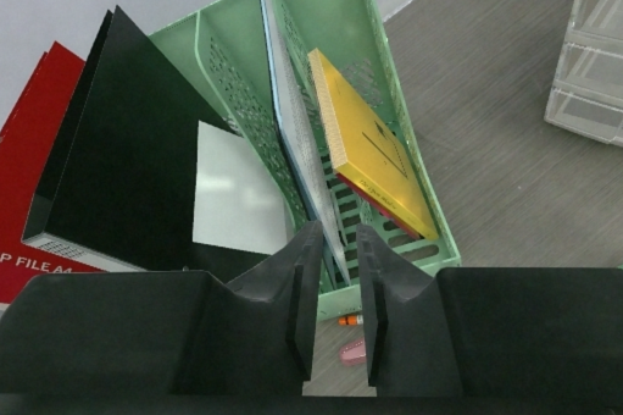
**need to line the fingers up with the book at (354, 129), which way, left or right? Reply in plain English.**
Right, judging by the image.

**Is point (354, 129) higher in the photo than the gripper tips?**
Yes.

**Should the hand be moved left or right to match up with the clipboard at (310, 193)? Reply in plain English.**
The clipboard at (310, 193)? left.

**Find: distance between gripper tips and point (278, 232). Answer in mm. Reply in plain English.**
Around 240 millimetres to point (278, 232).

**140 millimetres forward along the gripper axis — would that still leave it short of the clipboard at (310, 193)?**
No.

